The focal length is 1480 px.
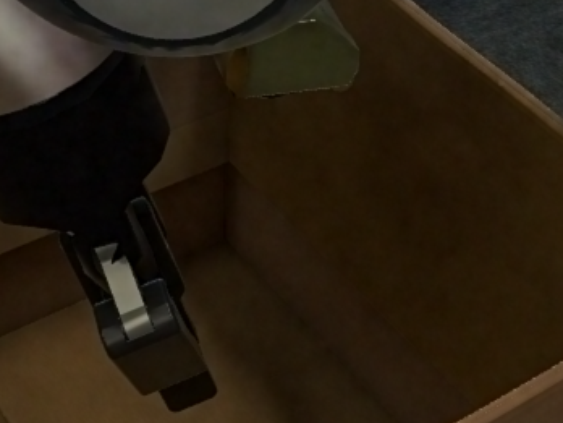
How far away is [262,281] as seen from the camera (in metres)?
0.874

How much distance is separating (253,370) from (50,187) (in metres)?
0.335

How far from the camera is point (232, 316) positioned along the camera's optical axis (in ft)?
2.793

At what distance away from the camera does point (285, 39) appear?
466mm

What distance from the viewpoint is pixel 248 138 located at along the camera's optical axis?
2.648ft

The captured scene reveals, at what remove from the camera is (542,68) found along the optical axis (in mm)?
2280

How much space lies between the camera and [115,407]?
2.619 ft

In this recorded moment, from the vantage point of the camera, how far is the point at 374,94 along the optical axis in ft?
2.248

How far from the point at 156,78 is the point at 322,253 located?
0.125 metres

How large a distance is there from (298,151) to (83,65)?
297 mm

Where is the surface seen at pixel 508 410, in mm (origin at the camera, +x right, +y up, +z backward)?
(73, -64, -473)

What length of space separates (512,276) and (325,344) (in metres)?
0.212

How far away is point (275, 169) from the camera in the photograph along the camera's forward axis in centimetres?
79.3

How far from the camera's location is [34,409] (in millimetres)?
795

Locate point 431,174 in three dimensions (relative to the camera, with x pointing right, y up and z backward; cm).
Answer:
(6.8, 1.7, -67.0)

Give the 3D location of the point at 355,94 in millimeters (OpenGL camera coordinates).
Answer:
(35, 55, -700)
